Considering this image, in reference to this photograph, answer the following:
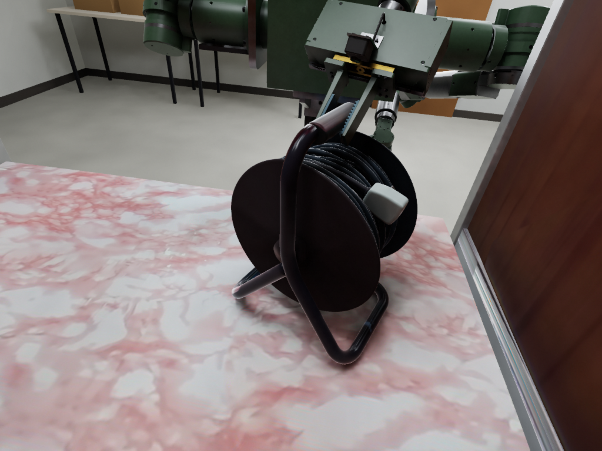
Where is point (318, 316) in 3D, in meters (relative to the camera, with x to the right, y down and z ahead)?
(0.022, 0.116, 0.427)

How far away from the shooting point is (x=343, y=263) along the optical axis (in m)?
0.40

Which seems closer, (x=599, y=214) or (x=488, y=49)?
(x=599, y=214)

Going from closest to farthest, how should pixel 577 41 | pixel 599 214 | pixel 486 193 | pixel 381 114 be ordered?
pixel 599 214 < pixel 577 41 < pixel 486 193 < pixel 381 114

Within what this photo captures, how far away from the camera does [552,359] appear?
492 millimetres

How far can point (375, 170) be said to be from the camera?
43.9 centimetres

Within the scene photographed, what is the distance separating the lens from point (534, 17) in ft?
2.08

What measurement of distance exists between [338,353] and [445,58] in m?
0.61

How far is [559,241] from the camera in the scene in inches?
19.94

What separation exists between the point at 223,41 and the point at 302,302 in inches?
23.46

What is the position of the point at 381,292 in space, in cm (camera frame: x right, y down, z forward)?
(13.6, 11.3, 56.7)

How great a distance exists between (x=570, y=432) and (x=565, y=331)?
0.423ft

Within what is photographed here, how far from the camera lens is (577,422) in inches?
17.10

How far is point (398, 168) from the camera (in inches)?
17.51

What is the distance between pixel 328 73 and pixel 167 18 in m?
0.48

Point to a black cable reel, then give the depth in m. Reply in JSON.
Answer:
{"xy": [288, 226], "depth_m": 0.368}

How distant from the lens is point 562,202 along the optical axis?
0.51m

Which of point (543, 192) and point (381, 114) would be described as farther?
point (381, 114)
